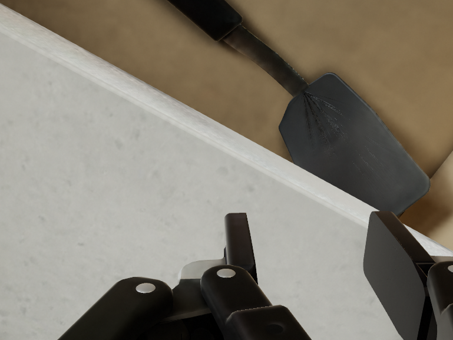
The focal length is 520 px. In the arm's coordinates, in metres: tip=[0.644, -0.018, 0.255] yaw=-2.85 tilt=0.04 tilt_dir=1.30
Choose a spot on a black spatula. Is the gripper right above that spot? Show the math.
Black spatula: at (348, 133)
Spot straight below the gripper: (254, 86)
Gap right in the picture: about 0.068 m
Gap up in the picture: about -0.028 m
Picture right, in the arm's axes = (cos(yaw), sin(yaw)) = (cos(-2.85), sin(-2.85)) = (-0.958, -0.287)
Picture up, in the arm's axes = (-sin(yaw), cos(yaw)) = (0.287, -0.958)
Move = gap right * picture right + gap up * picture up = 0.068 * (-0.958, -0.287) + (-0.028) * (0.287, -0.958) = (-0.073, 0.007) m
Target = tip + move = (0.644, -0.018) + (-0.073, 0.007) = (0.571, -0.011) m
Distance to move = sqrt((-0.073)^2 + 0.007^2) = 0.073 m
Lined up (within 0.02 m)? 0.073 >= 0.02, so no
